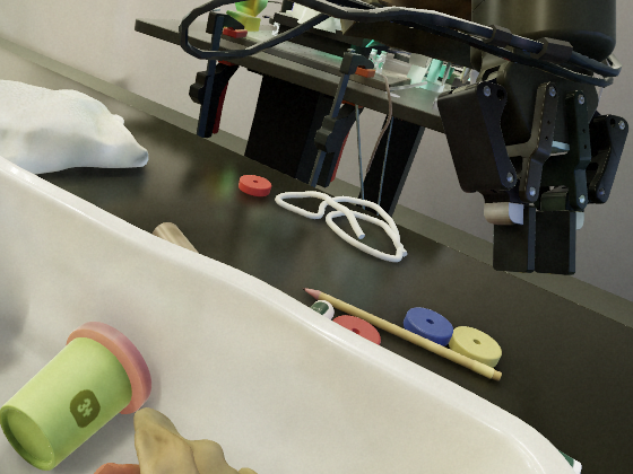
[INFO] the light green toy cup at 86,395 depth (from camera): 24.0 cm
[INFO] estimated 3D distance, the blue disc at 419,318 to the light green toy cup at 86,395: 27.4 cm
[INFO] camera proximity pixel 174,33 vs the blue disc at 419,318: the blue disc at 419,318
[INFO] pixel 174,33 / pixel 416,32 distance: 56.1 cm
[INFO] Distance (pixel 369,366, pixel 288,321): 3.8 cm
